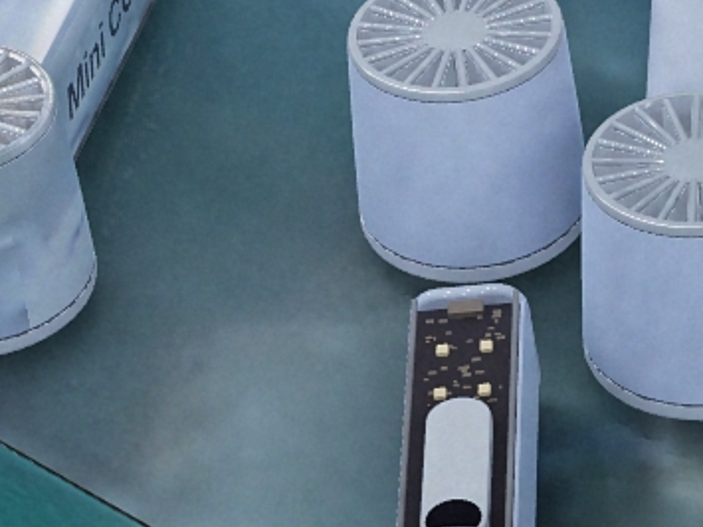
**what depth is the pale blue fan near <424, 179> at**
around 1.04 metres

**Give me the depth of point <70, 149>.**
around 1.05 metres

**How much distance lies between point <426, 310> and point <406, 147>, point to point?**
around 0.04 metres

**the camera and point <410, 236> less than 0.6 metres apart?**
no

